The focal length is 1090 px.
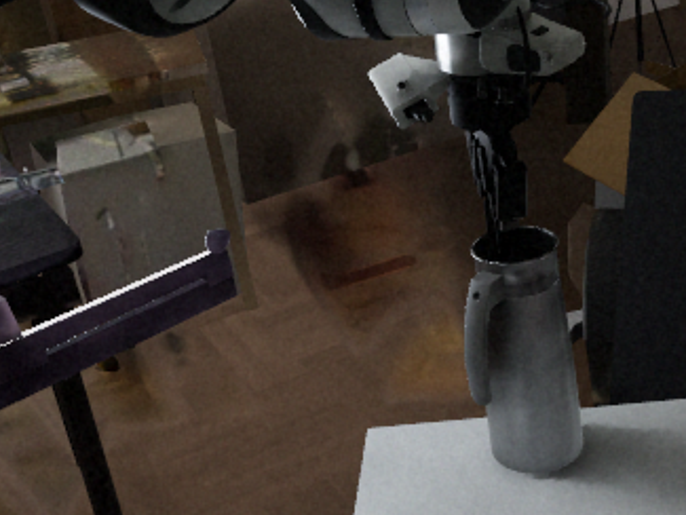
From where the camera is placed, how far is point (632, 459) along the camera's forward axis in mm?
1060

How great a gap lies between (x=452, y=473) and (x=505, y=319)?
186 millimetres

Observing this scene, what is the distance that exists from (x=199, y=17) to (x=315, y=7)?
368 millimetres

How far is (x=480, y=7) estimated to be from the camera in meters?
0.832

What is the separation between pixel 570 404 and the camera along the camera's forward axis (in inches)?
41.37

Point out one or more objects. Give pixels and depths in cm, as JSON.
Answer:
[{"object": "steel jug", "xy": [522, 383], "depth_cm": 102.6}]

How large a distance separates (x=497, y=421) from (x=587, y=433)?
113 millimetres

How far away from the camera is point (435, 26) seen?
85.2 cm

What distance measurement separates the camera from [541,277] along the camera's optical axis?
3.243 ft

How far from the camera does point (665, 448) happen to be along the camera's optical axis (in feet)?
3.495

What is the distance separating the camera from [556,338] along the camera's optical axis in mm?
1016

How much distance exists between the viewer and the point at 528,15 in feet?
3.084

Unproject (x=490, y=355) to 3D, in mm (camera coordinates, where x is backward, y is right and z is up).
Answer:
(-1036, 141, -94)

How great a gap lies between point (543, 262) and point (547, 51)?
197 millimetres

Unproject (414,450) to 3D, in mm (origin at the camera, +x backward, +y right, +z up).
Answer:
(-1140, 76, -202)
